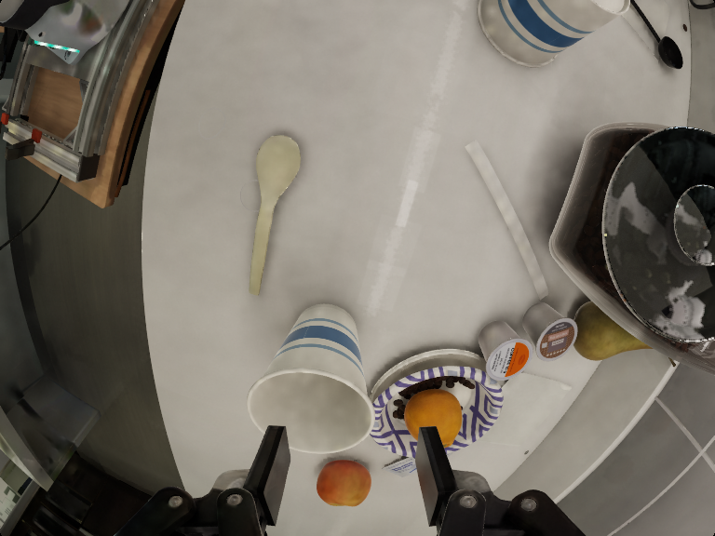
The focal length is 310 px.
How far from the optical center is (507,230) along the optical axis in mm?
258

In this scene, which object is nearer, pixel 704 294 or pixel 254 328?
pixel 704 294

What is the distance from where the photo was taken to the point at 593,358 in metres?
0.25

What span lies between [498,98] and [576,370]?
348 mm

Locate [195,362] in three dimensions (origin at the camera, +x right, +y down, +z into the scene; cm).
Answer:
(-19.3, 11.2, 31.8)

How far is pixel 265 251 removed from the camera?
0.26 metres

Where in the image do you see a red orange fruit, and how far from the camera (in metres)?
[350, 485], 0.329 metres

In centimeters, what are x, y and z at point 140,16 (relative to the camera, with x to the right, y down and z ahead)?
(-27.8, -32.2, 22.5)

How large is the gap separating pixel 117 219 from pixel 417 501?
1.56 metres

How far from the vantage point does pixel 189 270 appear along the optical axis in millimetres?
275

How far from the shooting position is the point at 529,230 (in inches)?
10.11

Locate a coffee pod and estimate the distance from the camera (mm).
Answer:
[496,345], 255 mm

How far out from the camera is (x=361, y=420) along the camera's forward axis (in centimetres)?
20.9

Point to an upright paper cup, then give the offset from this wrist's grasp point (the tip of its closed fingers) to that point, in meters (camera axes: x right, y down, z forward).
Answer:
[318, 366], offset (-0.022, -0.012, 0.067)

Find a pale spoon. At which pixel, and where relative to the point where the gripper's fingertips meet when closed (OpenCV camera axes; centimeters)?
(274, 152), offset (-6.6, -16.9, 11.7)

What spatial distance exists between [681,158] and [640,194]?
39mm

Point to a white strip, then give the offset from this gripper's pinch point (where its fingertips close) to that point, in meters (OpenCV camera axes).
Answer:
(517,231), offset (0.149, -0.107, 0.137)

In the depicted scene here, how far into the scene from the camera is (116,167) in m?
0.33

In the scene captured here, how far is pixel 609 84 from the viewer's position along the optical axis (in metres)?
0.20

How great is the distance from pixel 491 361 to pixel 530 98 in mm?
242

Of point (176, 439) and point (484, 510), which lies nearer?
point (484, 510)

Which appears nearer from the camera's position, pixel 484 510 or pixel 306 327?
pixel 484 510
